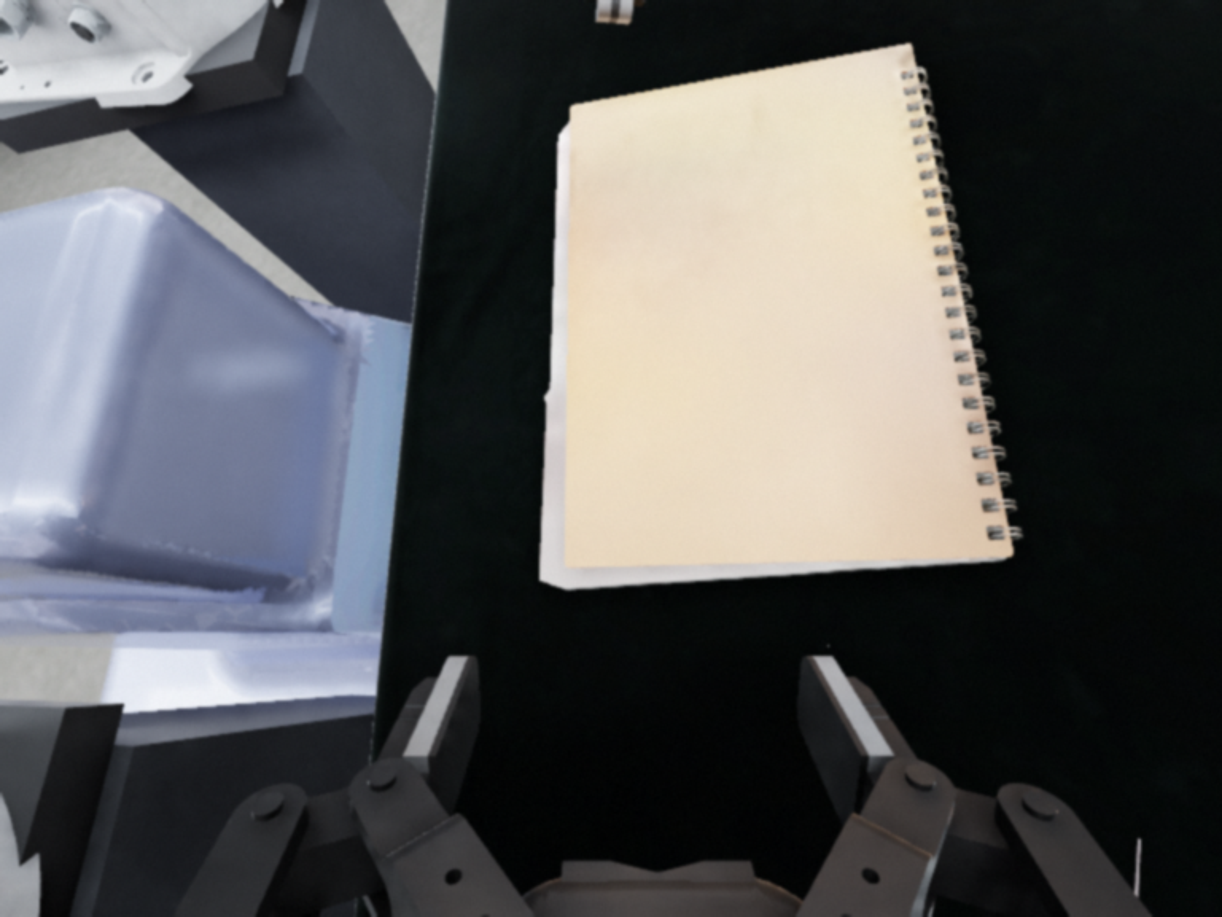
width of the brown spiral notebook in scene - 0.15 m.
